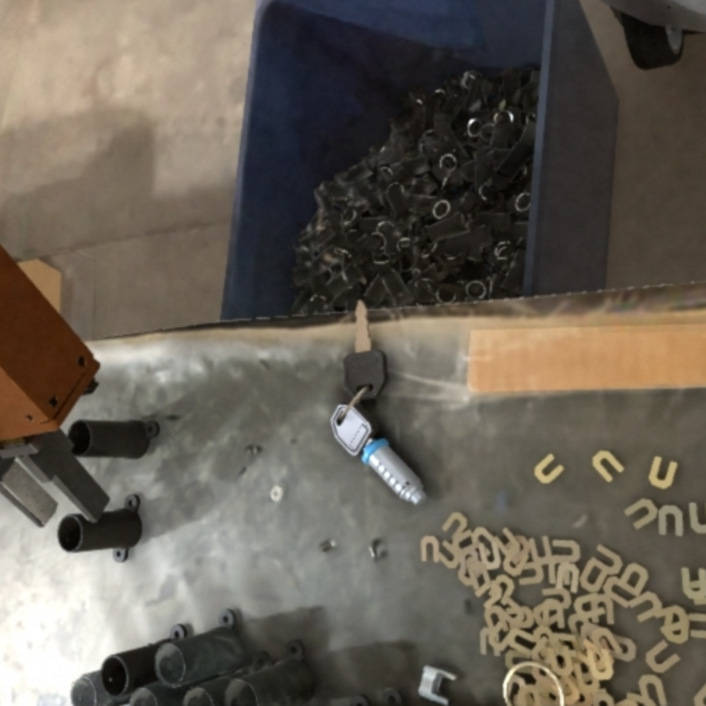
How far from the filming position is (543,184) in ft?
2.81

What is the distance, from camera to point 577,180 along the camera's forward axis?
39.64 inches

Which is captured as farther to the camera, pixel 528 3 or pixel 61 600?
pixel 528 3

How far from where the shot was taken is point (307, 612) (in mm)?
443

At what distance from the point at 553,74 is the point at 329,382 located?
553mm

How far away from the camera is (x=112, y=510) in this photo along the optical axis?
1.713ft

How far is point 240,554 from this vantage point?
0.47m

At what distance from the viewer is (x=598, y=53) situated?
3.500ft

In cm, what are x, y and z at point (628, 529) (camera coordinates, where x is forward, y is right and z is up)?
(36.5, 11.4, -7.3)

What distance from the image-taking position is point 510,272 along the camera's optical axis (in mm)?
958

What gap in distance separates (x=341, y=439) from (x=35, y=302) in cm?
16.2

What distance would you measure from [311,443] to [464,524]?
0.309 feet

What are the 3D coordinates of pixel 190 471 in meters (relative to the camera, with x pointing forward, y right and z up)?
(0.493, -0.095, -0.068)

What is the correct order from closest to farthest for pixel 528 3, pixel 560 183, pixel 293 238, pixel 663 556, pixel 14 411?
pixel 663 556 < pixel 14 411 < pixel 560 183 < pixel 528 3 < pixel 293 238

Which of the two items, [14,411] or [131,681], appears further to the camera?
[131,681]

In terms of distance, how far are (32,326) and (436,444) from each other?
0.20 m

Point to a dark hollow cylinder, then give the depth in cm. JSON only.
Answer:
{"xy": [120, 534], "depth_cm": 49.3}

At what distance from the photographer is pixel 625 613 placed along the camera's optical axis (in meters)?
0.36
